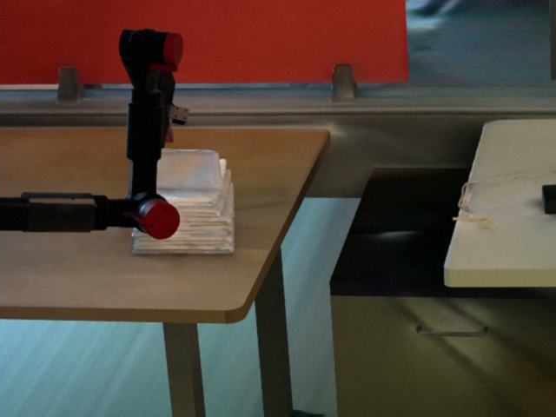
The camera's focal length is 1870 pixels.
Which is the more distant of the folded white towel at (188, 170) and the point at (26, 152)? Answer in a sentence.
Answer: My answer is the point at (26, 152).
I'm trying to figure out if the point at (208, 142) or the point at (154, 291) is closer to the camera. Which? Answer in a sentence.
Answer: It looks like the point at (154, 291) is nearer.
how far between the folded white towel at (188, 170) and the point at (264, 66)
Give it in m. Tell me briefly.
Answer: Close to 0.65 m.
